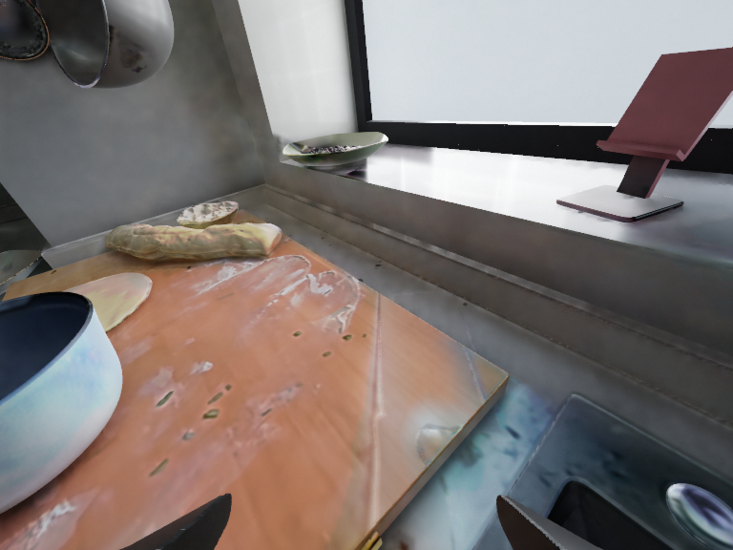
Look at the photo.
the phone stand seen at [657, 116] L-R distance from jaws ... 25.5 cm right
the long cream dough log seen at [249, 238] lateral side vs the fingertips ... left
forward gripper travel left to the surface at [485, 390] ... 14.8 cm
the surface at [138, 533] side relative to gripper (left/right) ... left
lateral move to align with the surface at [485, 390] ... 9.6 cm right
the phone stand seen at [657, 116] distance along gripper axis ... 13.3 cm
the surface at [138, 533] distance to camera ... 17.9 cm
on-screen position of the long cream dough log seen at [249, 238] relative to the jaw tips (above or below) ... above
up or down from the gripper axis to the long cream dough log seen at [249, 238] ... up
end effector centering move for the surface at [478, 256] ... 13.2 cm right / 12.6 cm up
